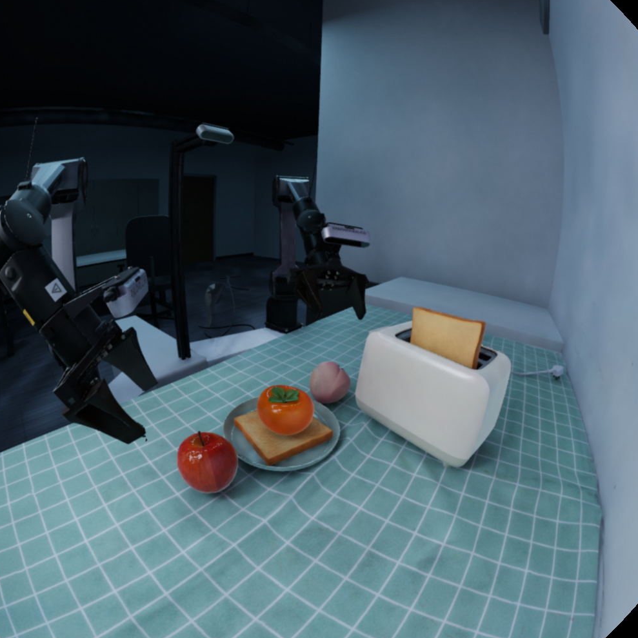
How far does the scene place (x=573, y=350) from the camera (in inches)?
27.64

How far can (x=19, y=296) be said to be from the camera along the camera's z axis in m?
0.176

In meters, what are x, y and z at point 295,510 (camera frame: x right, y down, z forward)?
(-0.026, 0.230, 0.315)

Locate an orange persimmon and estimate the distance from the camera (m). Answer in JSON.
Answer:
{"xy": [283, 406], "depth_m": 0.401}

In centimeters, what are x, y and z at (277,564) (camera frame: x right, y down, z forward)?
(-4.0, 25.8, 24.5)

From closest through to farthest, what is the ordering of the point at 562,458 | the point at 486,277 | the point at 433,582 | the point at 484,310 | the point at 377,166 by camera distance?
1. the point at 433,582
2. the point at 562,458
3. the point at 484,310
4. the point at 486,277
5. the point at 377,166

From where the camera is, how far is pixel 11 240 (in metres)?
0.159

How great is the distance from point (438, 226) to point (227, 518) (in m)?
1.623

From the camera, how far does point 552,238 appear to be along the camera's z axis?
1.178 metres

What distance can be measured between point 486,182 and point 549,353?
0.973m

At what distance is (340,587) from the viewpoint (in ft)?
0.731

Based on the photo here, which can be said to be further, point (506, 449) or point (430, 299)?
point (430, 299)

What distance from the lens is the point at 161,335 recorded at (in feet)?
3.231

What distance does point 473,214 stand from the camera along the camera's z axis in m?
1.397

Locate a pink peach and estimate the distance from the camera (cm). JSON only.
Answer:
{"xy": [330, 390], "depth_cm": 51.8}

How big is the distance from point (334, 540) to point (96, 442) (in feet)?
1.262

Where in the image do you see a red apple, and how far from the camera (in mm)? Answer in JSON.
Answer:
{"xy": [199, 460], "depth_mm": 301}

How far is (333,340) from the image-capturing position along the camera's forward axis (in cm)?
83.4

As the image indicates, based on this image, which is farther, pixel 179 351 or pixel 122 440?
pixel 179 351

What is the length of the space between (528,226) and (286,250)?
1.253 m
